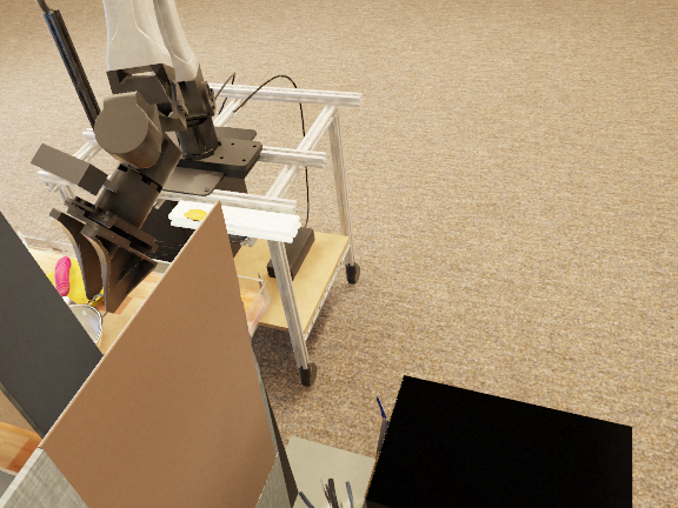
I wonder if the surface at (x=314, y=313) is further away from the camera than the surface at (x=377, y=301). True or false? -> false
What's the distance from my viewpoint to the surface at (x=456, y=101)? Tell me briefly. -> About 205 cm.
Which is at less depth: the surface at (x=259, y=119) or the surface at (x=317, y=403)? Answer in a sentence. -> I'd say the surface at (x=317, y=403).
